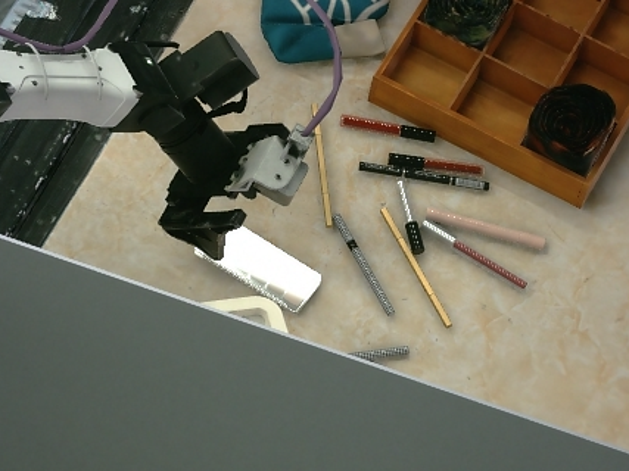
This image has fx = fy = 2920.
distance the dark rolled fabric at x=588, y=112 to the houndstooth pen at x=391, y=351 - 35cm.
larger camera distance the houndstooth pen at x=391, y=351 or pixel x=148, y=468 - The houndstooth pen at x=391, y=351.
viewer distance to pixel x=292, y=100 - 319cm.
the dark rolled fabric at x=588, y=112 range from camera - 314cm.
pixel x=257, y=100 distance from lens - 318cm.
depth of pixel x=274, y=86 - 319cm.
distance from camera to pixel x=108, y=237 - 307cm.
